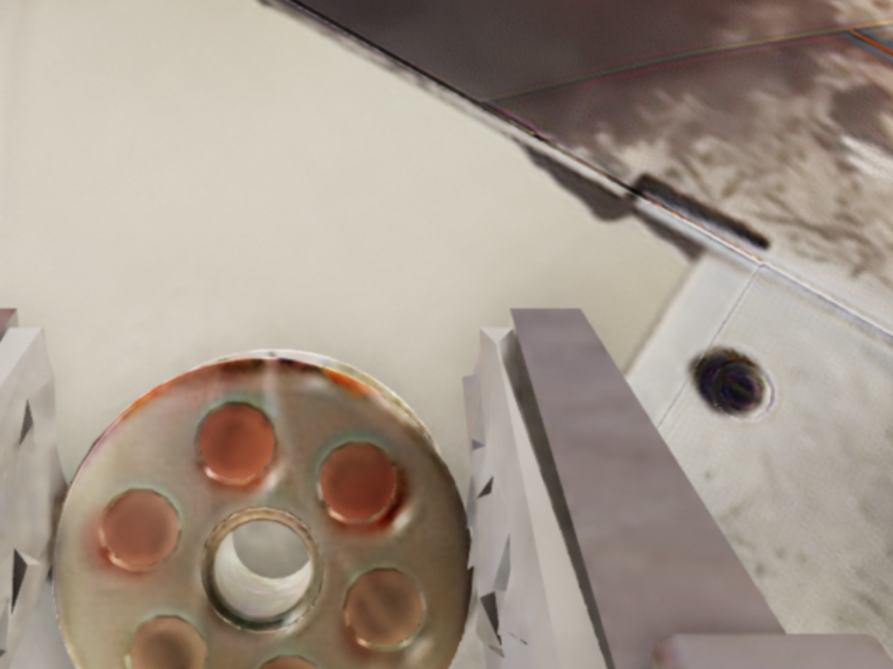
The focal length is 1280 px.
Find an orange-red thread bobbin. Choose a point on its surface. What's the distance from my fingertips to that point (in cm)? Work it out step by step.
Where the fingertips would meet: at (265, 430), depth: about 8.1 cm
Orange-red thread bobbin: at (368, 589), depth: about 7.9 cm
Forward = object depth - fingertip depth = 7.9 - 8.1 = -0.2 cm
Right of the fingertips: about 0.7 cm
Down from the fingertips: about 1.0 cm
Distance = sqrt(forward^2 + right^2 + down^2) = sqrt((-0.2)^2 + 0.7^2 + 1.0^2) = 1.2 cm
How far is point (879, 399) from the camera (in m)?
0.110
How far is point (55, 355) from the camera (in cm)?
11.3
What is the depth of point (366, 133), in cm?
12.4
